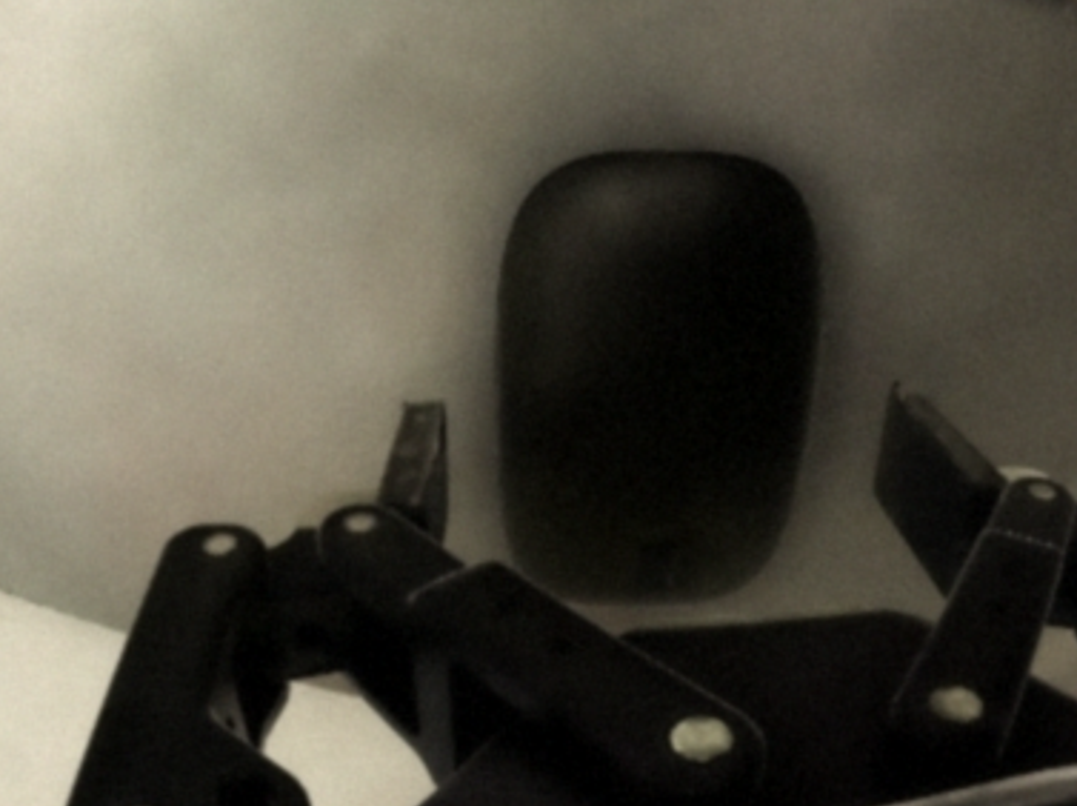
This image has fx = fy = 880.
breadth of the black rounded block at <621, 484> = 2.6 inches
